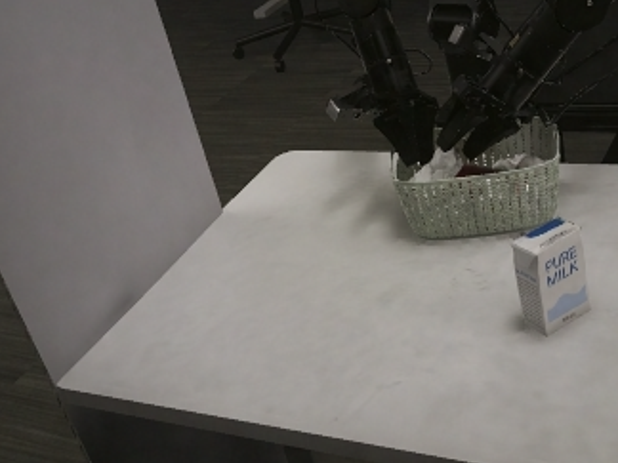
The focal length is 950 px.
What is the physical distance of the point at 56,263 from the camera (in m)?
1.132

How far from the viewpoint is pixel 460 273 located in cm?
113.9

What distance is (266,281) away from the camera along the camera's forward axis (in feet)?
4.034

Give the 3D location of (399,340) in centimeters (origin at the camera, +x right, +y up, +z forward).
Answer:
(10.1, -12.1, 105.5)

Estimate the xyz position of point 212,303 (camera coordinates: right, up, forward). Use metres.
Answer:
(-0.122, -0.092, 1.212)

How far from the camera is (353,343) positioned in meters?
1.069

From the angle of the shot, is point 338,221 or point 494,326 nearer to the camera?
point 494,326

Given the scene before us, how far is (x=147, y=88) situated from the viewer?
1.262m

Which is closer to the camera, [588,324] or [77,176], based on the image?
[588,324]

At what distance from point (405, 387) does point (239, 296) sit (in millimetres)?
308

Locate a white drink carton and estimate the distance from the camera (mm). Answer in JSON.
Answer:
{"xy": [556, 260], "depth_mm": 963}

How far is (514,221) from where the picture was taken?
1170 mm

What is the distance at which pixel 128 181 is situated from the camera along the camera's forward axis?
1235 millimetres

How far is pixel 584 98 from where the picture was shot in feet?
4.887

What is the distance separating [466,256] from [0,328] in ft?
6.467

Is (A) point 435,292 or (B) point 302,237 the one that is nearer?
(A) point 435,292

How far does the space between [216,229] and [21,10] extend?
0.438 meters

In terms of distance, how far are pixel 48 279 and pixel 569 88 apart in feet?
2.905
